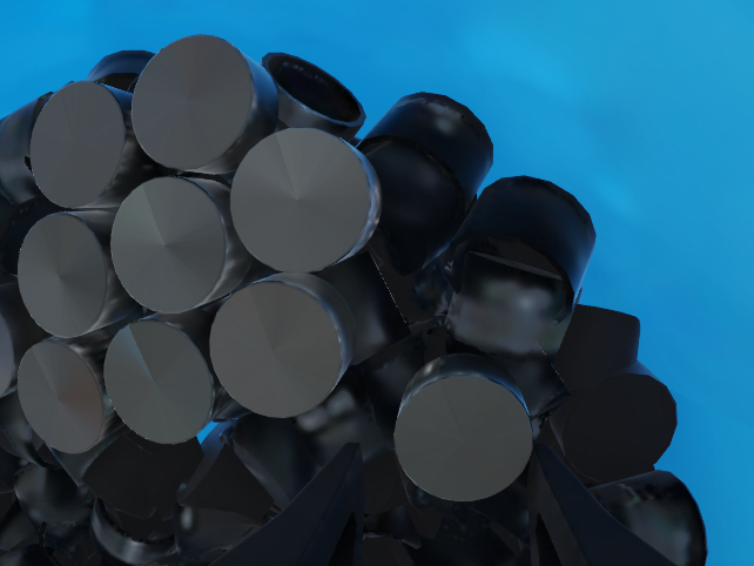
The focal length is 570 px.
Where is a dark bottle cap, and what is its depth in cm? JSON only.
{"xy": [182, 106], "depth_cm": 9.9}
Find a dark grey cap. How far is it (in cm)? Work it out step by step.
Pixel: (471, 452)
Endpoints: (463, 353), (463, 501)
Apparent size = 501 − 353 = 148 px
Actual size ≈ 3.1 cm
Distance = focal length × actual size ÷ apparent size = 570 × 3.1 ÷ 148 = 11.9 cm
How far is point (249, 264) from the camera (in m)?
0.121
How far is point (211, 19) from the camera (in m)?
0.118
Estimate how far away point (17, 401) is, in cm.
13.3
